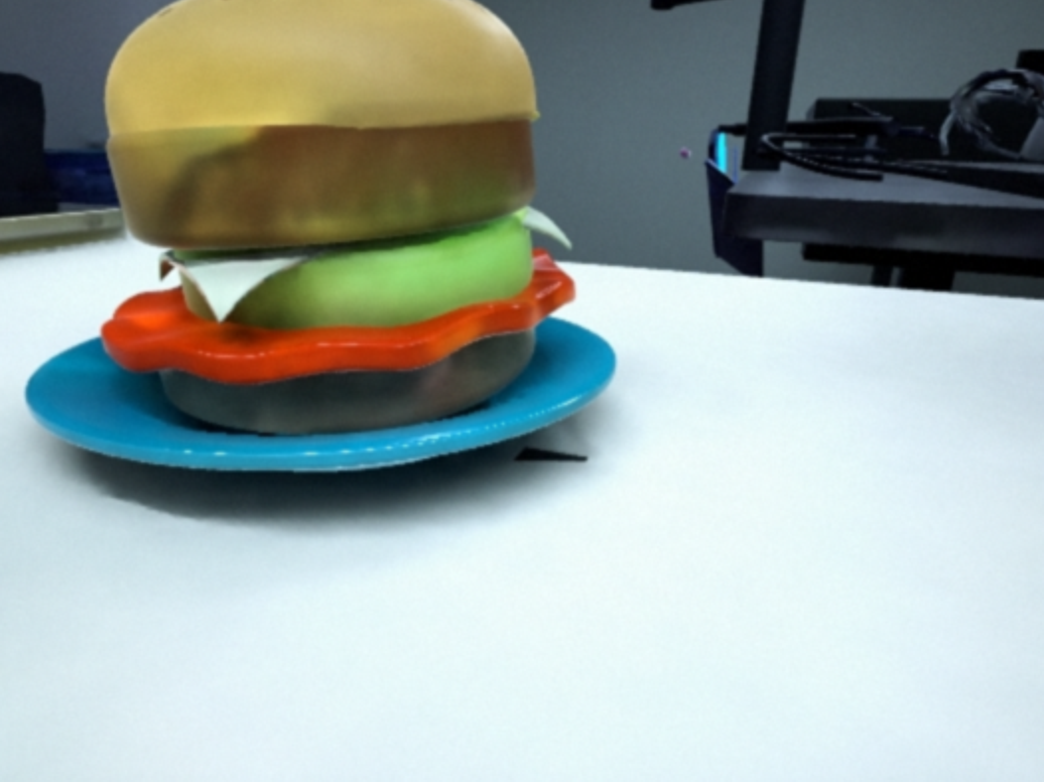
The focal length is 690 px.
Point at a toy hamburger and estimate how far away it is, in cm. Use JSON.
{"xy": [253, 44], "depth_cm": 8.5}
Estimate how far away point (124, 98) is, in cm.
9.3
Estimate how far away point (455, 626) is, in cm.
7.0
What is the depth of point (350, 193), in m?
0.089
